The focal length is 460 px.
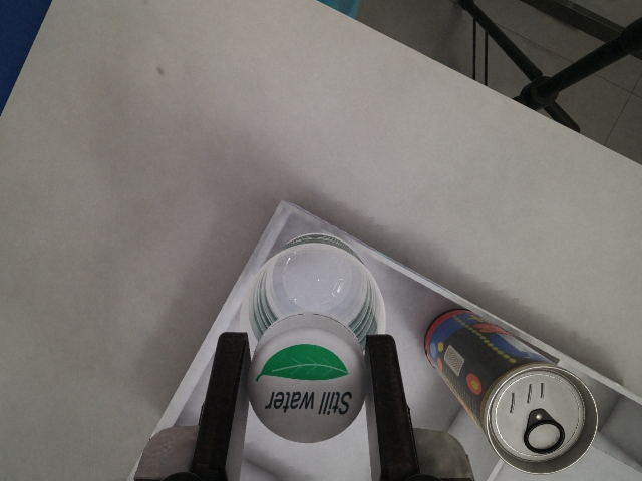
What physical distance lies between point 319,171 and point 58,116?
201 mm

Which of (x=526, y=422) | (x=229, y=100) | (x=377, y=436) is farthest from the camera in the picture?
(x=229, y=100)

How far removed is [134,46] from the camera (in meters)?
0.346

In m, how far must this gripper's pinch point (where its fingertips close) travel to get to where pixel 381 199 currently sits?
0.235

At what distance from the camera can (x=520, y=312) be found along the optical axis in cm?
35.8

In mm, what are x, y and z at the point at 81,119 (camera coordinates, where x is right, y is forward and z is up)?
(-180, 349, 91)

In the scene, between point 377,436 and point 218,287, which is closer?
point 377,436

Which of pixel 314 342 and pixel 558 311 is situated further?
pixel 558 311

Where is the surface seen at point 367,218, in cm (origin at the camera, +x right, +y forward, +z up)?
(3.6, 35.3, 1.6)

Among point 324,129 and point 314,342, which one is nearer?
point 314,342

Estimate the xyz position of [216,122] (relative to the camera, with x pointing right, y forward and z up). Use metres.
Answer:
(-0.079, 0.349, 0.089)

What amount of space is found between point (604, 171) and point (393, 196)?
161 millimetres

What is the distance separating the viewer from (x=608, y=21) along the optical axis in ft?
2.676

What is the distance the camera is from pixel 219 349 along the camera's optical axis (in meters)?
0.118

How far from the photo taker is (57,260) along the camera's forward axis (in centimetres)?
35.5

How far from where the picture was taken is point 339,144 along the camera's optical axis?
1.148ft

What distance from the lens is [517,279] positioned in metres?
0.356

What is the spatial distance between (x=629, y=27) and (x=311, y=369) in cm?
45.0

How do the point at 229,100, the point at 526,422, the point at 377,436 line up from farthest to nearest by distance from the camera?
1. the point at 229,100
2. the point at 526,422
3. the point at 377,436

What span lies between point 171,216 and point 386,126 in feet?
0.582

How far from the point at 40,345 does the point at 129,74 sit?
21.9cm

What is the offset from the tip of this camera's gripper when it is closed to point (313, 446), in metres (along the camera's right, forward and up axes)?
(-0.002, 0.229, -0.128)

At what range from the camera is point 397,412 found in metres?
0.105

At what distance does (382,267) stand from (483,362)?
0.390ft

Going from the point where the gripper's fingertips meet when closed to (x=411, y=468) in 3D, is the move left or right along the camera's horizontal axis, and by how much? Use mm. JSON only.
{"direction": "right", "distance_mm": 22}

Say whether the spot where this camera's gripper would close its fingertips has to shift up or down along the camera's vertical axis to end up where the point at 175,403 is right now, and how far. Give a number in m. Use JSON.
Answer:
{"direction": "down", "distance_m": 0.066}

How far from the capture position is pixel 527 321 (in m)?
0.358
